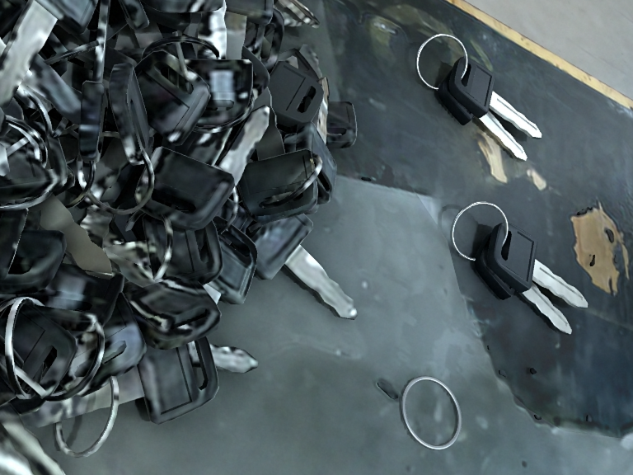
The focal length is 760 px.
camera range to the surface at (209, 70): 23.6 centimetres
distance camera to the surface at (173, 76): 23.4 centimetres
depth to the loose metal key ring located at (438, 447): 26.1 centimetres
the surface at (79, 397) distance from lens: 20.2 centimetres
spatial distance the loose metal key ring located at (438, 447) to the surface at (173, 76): 15.1 centimetres
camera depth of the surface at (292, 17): 29.7 centimetres
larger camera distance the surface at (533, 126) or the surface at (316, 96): the surface at (533, 126)
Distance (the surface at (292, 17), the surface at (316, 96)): 4.4 centimetres
